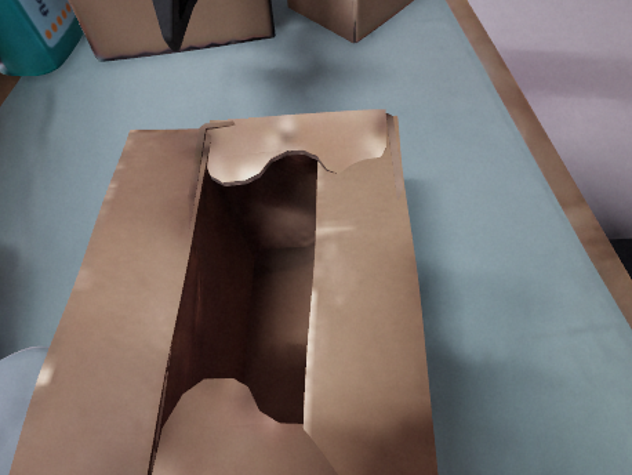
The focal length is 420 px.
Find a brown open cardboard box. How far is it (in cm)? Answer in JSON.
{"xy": [272, 325], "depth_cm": 33.8}
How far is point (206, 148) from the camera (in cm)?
24.4
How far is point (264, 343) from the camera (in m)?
0.33
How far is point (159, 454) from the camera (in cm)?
16.6
